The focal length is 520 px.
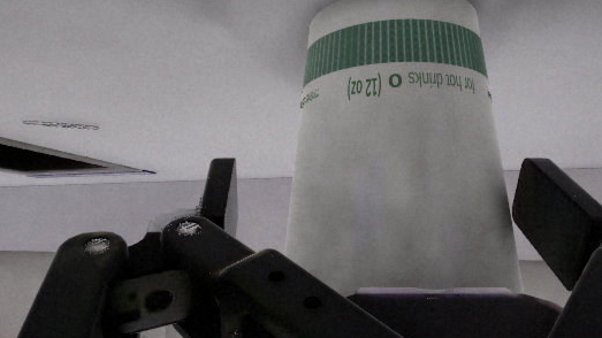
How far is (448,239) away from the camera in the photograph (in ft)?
0.461

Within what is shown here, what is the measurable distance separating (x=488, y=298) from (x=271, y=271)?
0.041 m

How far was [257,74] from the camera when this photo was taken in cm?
24.3

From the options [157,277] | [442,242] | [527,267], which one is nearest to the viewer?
[157,277]

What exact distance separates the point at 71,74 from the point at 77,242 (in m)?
0.161

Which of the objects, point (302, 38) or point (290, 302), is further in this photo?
point (302, 38)

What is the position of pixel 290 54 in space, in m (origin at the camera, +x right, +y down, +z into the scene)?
(-0.004, -0.048, 0.217)

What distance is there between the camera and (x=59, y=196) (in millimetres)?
746

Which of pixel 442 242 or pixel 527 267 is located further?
pixel 527 267

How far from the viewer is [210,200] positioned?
128 mm

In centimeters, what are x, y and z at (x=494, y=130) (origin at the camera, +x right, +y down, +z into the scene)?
(6.0, -1.2, 16.4)

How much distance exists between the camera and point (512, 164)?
53.9 centimetres

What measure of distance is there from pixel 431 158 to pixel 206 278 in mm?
76

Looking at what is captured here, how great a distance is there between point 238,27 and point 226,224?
92 mm

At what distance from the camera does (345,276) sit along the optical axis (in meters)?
0.143

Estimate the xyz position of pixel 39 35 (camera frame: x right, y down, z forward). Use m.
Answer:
(-0.101, -0.052, 0.194)

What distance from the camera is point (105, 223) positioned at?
0.718 metres

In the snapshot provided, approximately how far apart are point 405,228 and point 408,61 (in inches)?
1.94

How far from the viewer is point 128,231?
706mm

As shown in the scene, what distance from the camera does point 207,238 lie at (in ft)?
0.354

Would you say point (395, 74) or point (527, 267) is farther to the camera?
point (527, 267)

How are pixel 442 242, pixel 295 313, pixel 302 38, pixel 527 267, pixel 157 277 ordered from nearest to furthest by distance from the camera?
pixel 295 313
pixel 157 277
pixel 442 242
pixel 302 38
pixel 527 267

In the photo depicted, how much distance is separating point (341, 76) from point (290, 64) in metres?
0.075
